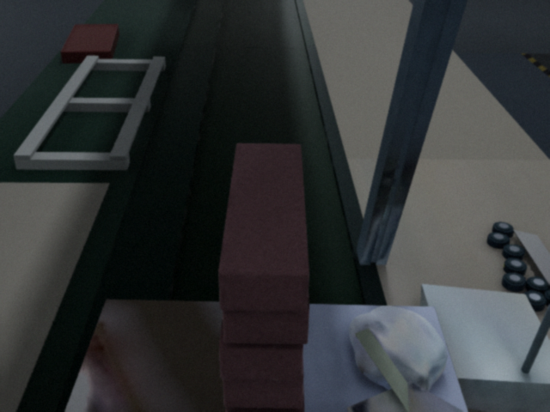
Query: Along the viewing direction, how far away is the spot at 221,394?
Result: 0.588m
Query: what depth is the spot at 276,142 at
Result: 1.232m
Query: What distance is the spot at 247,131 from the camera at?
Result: 1.271m
